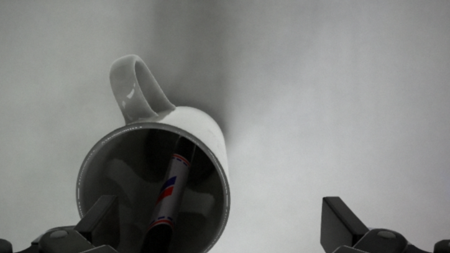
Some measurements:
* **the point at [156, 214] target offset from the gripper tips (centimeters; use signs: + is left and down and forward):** +3.6, +2.3, +4.7
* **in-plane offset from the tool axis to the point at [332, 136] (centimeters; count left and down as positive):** -9.7, -0.2
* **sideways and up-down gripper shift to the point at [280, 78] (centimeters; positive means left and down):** -5.2, -5.0
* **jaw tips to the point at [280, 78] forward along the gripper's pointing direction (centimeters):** 15.2
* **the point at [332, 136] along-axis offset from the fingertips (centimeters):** 14.9
